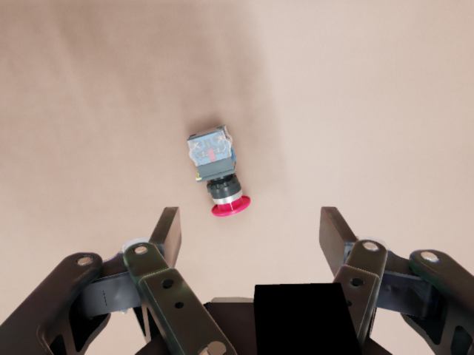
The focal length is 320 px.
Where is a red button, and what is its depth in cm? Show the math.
Position in the image: (219, 157)
Opposite edges: (205, 130), (231, 215)
Size in pixels = sqrt((231 - 205)^2 + (215 - 130)^2) = 89 px
Physical size: about 7.8 cm
Depth = focal length * physical size / size in pixels = 320 * 7.8 / 89 = 28.0 cm
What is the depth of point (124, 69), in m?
0.28
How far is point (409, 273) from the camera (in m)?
0.11
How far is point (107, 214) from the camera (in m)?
0.33
